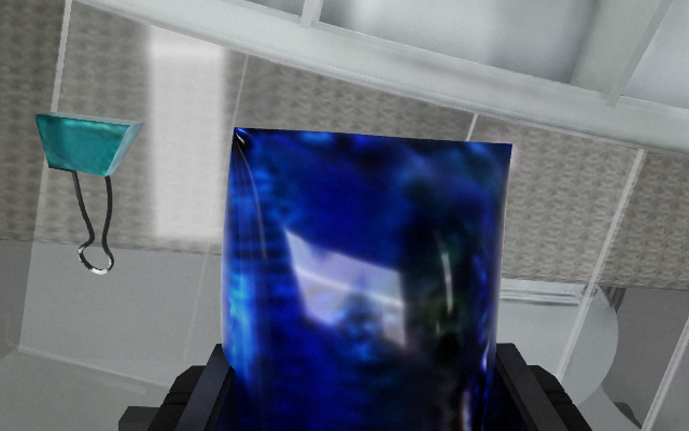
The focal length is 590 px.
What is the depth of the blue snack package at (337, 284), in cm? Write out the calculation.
Physical size ≈ 5.4 cm
Opposite edges: (220, 277), (499, 295)
Size in pixels = √((499 − 220)² + (295 − 277)²) = 280 px
Distance from the camera = focal length × physical size / size in pixels = 590 × 5.4 / 280 = 11.4 cm
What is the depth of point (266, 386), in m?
0.114
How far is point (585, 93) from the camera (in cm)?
11.0
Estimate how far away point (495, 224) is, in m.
0.113
